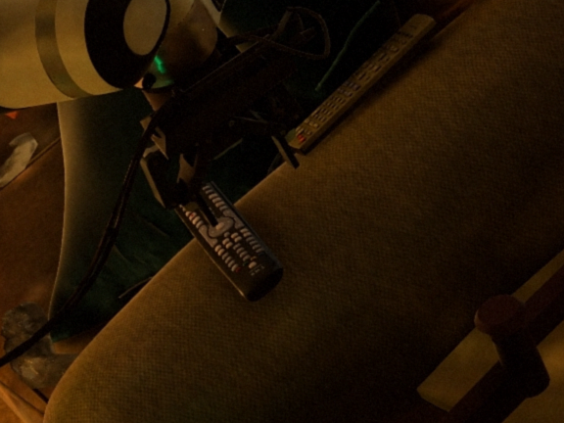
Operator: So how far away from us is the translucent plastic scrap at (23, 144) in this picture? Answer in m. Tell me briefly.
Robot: It's 2.54 m away.
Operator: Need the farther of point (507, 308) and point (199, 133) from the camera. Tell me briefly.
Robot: Farther: point (199, 133)
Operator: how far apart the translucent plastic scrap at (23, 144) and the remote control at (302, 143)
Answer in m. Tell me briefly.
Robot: Just about 0.70 m.
